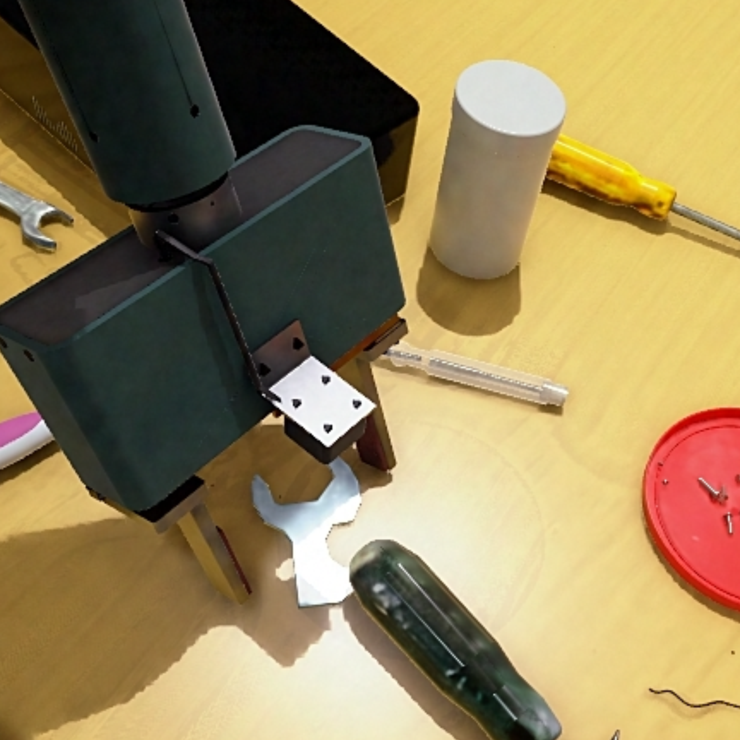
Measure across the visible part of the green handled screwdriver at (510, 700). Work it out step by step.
Real size ≈ 2.7 cm
Edges: (481, 727), (529, 684)
Apparent size = √((529 − 481)² + (727 − 684)²) = 64 px
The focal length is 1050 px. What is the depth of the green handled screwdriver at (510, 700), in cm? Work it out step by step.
Distance = focal length × real size ÷ apparent size = 1050 × 2.7 ÷ 64 = 44.3 cm
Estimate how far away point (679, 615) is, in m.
0.501
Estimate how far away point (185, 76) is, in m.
0.331
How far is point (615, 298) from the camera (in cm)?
60.1
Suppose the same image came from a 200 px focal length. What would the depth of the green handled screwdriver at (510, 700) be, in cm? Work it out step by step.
Distance = focal length × real size ÷ apparent size = 200 × 2.7 ÷ 64 = 8.4 cm
